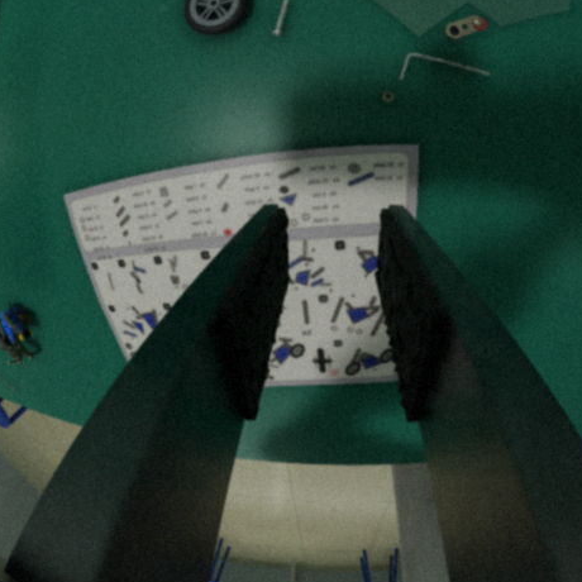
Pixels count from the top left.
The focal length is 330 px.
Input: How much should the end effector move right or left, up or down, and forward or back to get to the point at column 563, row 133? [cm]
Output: 14.0 centimeters right, 4.1 centimeters up and 9.7 centimeters forward
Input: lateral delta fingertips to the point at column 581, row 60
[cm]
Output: 15.1 centimeters right
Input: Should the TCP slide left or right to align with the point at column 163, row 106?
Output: left
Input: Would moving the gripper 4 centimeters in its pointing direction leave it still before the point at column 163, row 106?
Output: yes
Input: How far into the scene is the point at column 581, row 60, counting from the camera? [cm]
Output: ~13.2 centimeters
